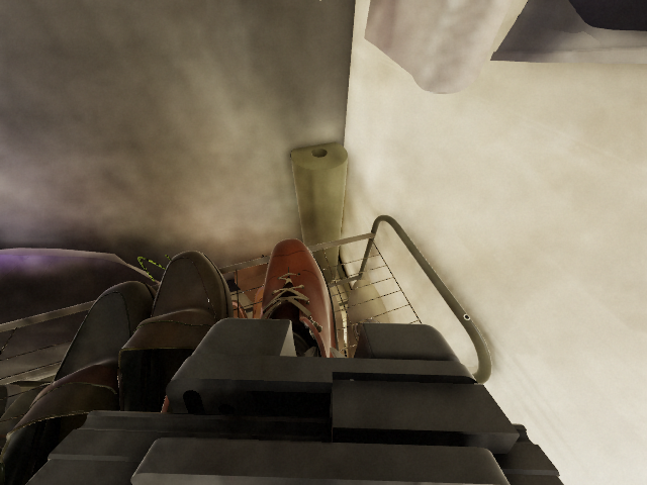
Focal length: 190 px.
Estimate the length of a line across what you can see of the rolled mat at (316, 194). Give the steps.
Actual size ≈ 13.0 cm
Edges: (297, 197), (344, 190)
Size in the image = √((344 - 297)² + (197 - 190)²) = 48 px
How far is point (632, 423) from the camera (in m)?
0.137
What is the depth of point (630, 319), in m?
0.128
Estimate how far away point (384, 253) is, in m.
0.441
